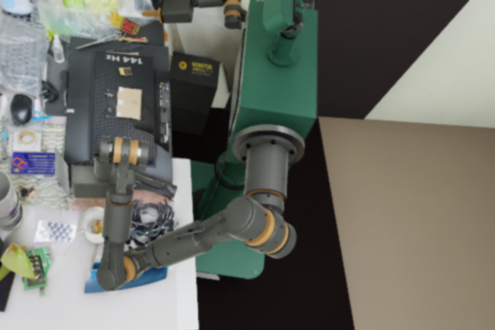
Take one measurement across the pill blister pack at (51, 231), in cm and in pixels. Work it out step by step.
Physical size ≈ 10.5 cm
Edge pixels: (36, 231), (75, 231)
Apparent size = 75 − 36 = 39 px
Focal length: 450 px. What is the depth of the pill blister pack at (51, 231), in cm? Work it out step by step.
Depth = focal length × physical size / apparent size = 450 × 10.5 / 39 = 121.2 cm
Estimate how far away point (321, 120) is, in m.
2.585
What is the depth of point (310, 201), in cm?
236.2
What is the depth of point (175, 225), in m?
1.339
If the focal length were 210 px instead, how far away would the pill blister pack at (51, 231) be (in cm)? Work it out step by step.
Depth = focal length × physical size / apparent size = 210 × 10.5 / 39 = 56.5 cm
